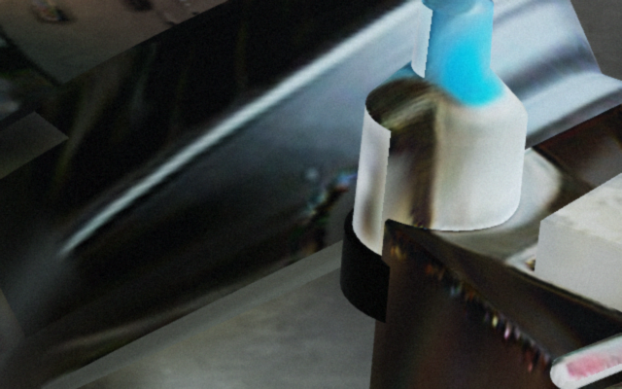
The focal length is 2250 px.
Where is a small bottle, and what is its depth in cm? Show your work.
Position in the image: (466, 162)
Edges: (359, 154), (522, 170)
Size in the image = √((522 − 359)² + (170 − 154)²) = 164 px
Physical size ≈ 5.0 cm
Distance = focal length × physical size ÷ size in the image = 2250 × 5.0 ÷ 164 = 68.6 cm
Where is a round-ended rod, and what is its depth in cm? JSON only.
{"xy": [592, 363], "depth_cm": 55.5}
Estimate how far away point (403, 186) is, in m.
0.68
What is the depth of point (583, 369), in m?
0.55
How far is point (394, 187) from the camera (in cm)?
68.2
